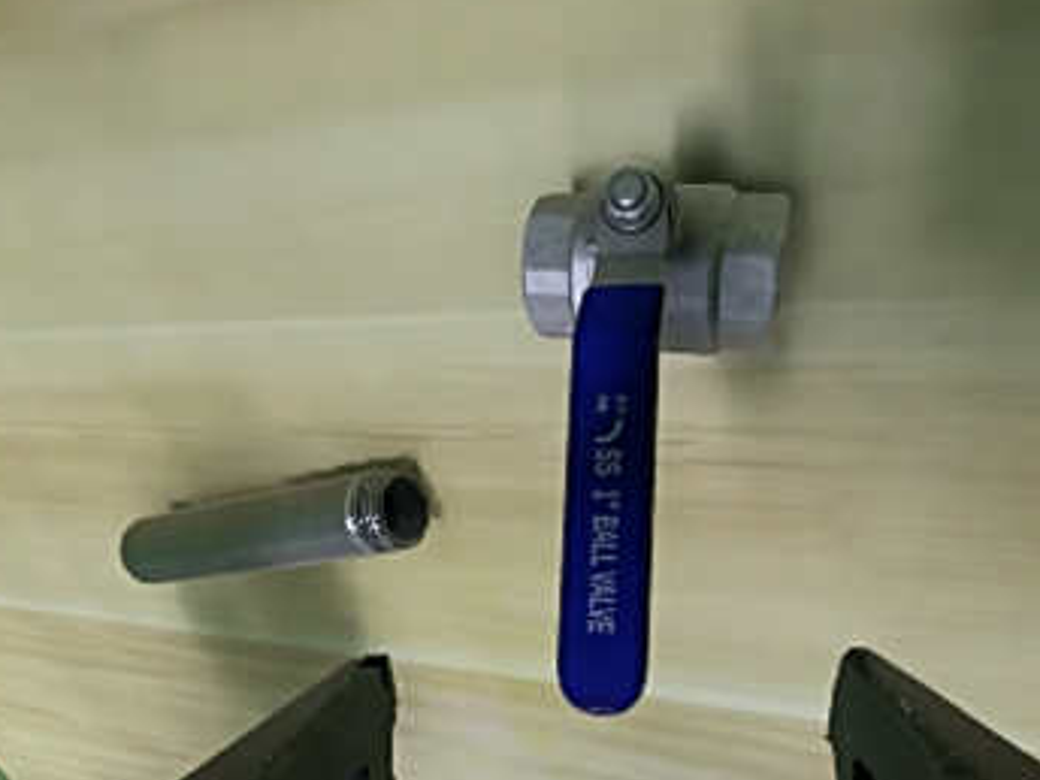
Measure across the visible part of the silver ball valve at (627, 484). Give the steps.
Real size: about 11.0 cm
Edges: (602, 716), (661, 181)
Size in the image = sqrt((661 - 602)^2 + (716 - 181)^2) = 538 px
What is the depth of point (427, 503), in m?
0.291
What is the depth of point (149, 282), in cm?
27.7
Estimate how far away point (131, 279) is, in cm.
27.9
